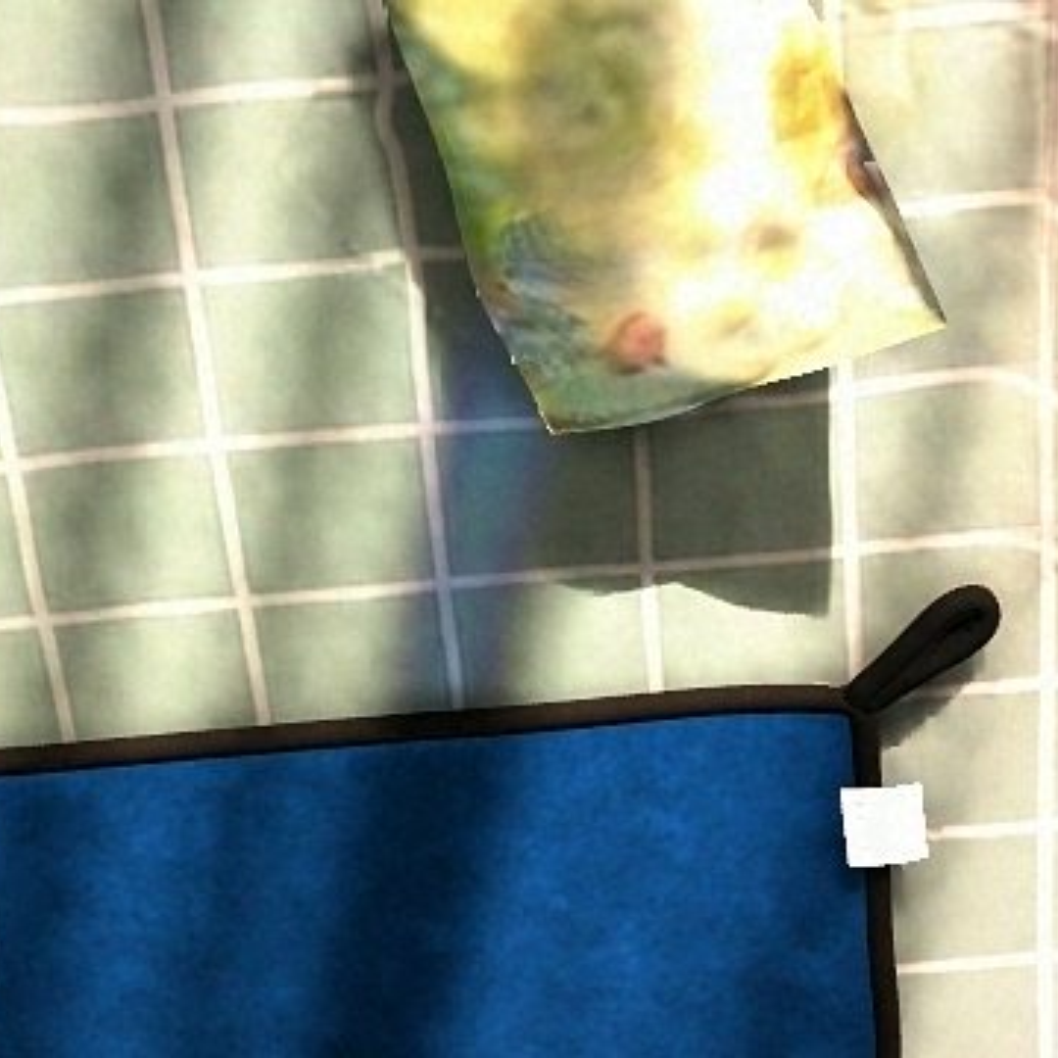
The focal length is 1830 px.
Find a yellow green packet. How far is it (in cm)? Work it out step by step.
Pixel: (606, 277)
Edges: (458, 230), (851, 104)
Size in pixels = √((851 - 458)² + (230 - 104)²) = 413 px
Real size ≈ 8.5 cm
Depth = focal length · real size / size in pixels = 1830 · 8.5 / 413 = 37.7 cm
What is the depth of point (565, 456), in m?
0.414
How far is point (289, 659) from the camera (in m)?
0.433
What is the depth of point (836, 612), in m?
0.428
